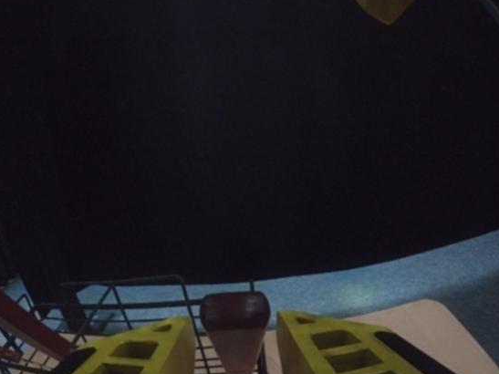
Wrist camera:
Question: If I wanted my jaws lined up with the spot at pixel 431,316, how far would I slide sideways (mm)?
Answer: The horizontal offset in the image from the tool tip to the spot at pixel 431,316 is 252 millimetres right.

Question: How far must the jaws travel forward to reach the level of the spot at pixel 431,316 (mm)?
Answer: The gripper's remaining advance to be level with the spot at pixel 431,316 is 133 millimetres.

